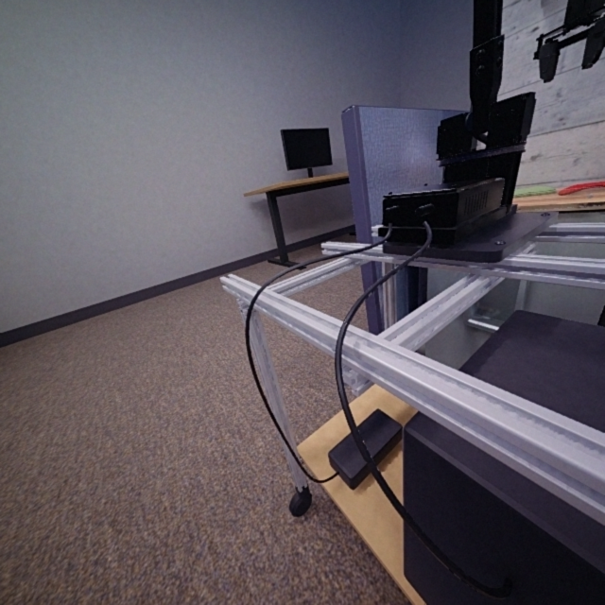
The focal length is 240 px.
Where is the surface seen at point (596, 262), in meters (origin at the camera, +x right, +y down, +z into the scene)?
(0.241, -0.033, 0.196)

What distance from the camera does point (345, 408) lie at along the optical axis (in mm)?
126

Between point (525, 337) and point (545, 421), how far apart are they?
221 millimetres

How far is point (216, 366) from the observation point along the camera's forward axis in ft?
3.494

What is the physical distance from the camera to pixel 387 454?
424 millimetres

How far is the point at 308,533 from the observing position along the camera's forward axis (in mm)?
485

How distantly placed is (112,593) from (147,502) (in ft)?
0.495

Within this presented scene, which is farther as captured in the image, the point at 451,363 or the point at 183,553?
the point at 451,363

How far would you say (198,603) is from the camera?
0.425 metres

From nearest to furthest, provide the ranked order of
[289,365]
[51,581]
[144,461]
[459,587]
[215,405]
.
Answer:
[459,587] → [51,581] → [144,461] → [215,405] → [289,365]

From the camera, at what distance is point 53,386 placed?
1.151 metres

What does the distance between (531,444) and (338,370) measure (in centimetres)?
7.8

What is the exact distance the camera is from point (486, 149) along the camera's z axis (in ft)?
0.930

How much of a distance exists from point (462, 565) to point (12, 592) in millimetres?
858

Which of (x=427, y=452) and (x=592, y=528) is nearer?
(x=592, y=528)

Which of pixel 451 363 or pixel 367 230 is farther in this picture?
pixel 451 363

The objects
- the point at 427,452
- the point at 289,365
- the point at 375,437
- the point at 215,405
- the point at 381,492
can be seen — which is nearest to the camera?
the point at 427,452

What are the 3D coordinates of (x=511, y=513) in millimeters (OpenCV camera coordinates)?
(119, 120, 135)

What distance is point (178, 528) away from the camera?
53.2 centimetres

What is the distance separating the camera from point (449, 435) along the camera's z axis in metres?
0.176

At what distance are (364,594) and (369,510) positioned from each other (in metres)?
0.177

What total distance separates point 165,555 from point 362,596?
39.5 cm

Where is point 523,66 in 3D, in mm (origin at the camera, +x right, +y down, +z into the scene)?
(500, -534, 542)
